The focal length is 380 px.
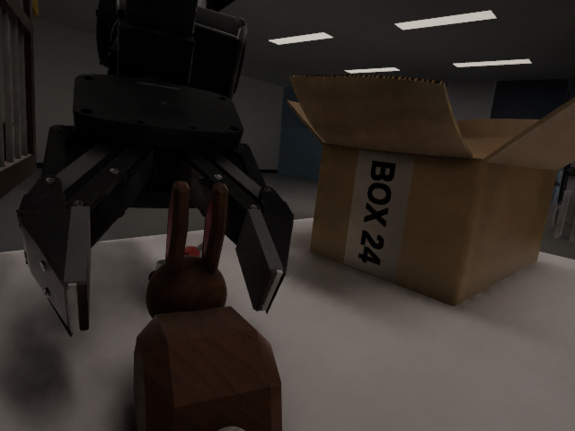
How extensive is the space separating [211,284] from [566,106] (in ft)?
0.703

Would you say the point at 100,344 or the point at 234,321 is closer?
the point at 234,321

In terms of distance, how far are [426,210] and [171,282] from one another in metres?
0.196

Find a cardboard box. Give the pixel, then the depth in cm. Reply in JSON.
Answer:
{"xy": [388, 203], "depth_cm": 28.9}

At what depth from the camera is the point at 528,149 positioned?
0.257 metres

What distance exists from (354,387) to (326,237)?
0.608ft

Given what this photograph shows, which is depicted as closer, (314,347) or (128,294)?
(314,347)

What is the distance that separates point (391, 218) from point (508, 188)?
0.091m

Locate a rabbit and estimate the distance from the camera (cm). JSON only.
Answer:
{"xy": [173, 354], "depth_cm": 10.4}

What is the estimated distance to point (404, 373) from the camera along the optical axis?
0.573 feet

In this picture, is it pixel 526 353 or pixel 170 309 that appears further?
pixel 526 353

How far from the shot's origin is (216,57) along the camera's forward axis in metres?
0.315

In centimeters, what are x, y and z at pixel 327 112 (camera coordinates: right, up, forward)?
(3.1, 7.9, 28.7)

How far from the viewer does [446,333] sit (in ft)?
0.714

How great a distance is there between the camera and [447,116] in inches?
8.36

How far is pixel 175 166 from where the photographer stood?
7.94 inches

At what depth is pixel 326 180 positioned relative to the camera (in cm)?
33.5

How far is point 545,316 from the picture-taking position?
0.841 feet

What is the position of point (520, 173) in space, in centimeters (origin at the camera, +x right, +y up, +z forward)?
(18.6, 3.3, 29.4)
